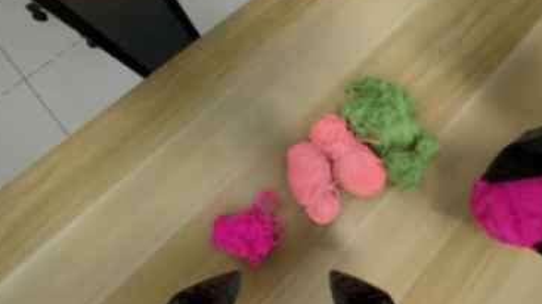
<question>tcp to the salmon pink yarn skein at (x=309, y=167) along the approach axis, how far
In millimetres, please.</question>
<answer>43mm.</answer>
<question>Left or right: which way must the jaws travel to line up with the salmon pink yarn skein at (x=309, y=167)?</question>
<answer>Right.</answer>
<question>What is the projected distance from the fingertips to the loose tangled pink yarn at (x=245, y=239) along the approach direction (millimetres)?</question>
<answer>49mm.</answer>
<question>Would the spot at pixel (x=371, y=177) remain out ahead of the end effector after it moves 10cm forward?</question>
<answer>No.</answer>
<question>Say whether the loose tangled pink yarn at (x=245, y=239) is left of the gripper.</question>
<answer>Yes.</answer>
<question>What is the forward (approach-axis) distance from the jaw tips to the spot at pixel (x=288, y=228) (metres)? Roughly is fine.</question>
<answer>0.08m.</answer>
